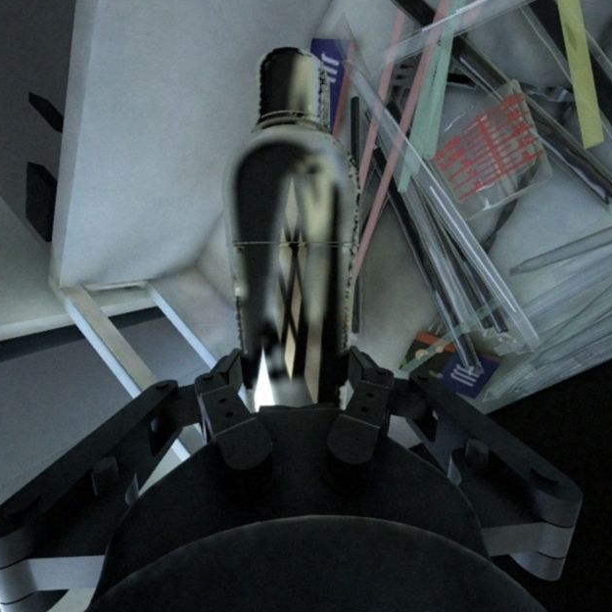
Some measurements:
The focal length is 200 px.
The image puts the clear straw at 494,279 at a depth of 13.0 centimetres.
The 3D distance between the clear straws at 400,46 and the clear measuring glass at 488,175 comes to 8.4 centimetres.
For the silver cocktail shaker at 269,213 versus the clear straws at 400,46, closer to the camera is the silver cocktail shaker.
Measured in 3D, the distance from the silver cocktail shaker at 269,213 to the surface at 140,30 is 11.6 centimetres.
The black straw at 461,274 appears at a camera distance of 14.4 centimetres.
